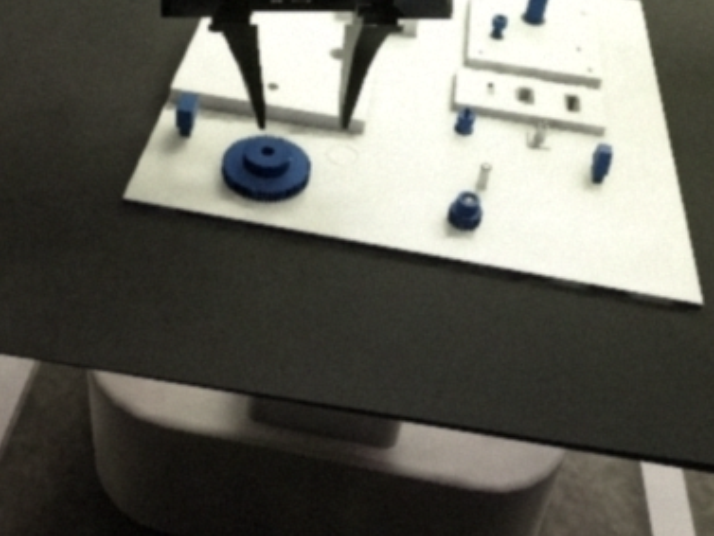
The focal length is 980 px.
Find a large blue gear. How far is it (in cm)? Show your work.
Pixel: (254, 161)
Opposite edges: (222, 169), (310, 169)
Span in the image = 310 - 222 = 88 px
Physical span: about 6.1 cm
Distance from the camera = focal length * physical span / span in the image = 980 * 6.1 / 88 = 67.9 cm
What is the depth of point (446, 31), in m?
0.85
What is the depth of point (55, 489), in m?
1.43
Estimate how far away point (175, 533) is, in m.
1.34
